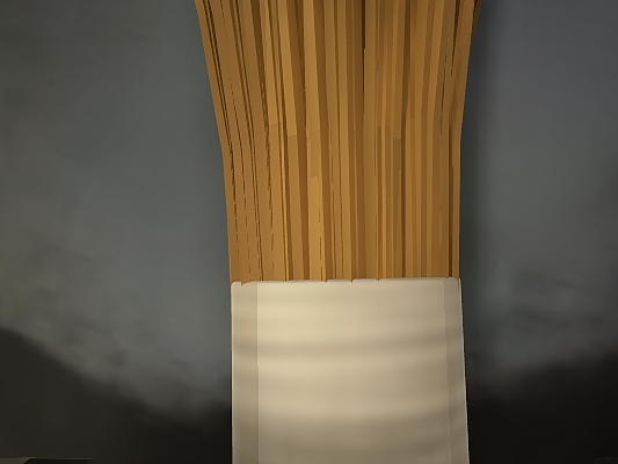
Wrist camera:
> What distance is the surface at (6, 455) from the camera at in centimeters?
about 14.6 cm
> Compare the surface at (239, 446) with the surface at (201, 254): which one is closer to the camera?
the surface at (239, 446)
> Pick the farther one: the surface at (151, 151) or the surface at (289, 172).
the surface at (151, 151)
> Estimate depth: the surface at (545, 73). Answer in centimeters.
about 13.6 cm
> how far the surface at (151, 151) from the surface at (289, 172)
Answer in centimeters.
about 6.0 cm
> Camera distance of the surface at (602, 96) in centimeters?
about 13.5 cm
